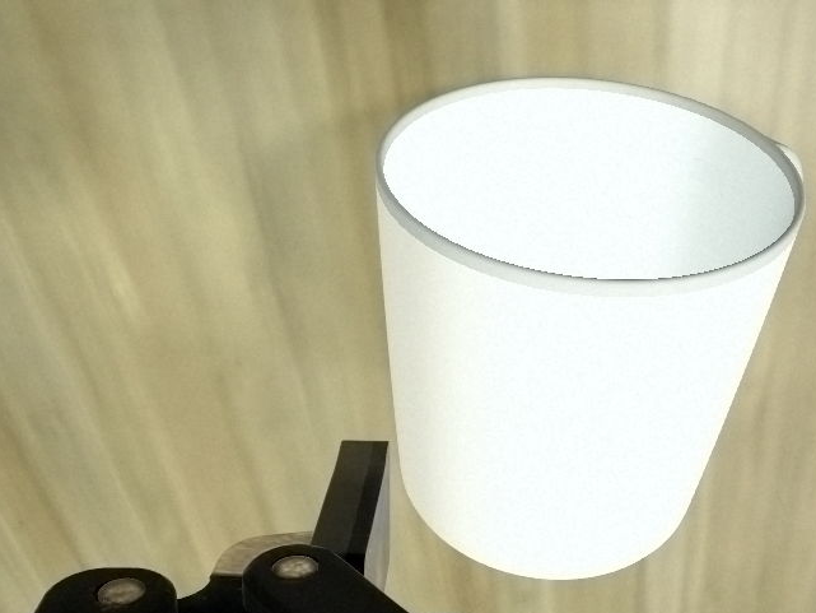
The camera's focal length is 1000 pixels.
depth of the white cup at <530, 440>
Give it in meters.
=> Estimated at 0.169 meters.
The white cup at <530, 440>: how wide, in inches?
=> 2.6 inches, roughly.
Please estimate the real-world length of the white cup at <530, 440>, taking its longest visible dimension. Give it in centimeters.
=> close to 9.8 centimeters
